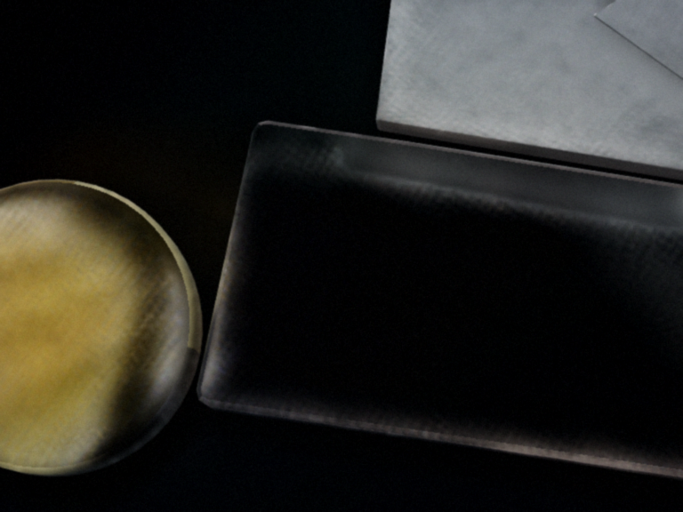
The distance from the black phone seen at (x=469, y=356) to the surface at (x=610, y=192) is 2.3 inches.
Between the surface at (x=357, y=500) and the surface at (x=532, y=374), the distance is 2.4 inches.
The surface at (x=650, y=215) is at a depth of 21.6 inches.
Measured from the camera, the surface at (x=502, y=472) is 22.0 inches away.
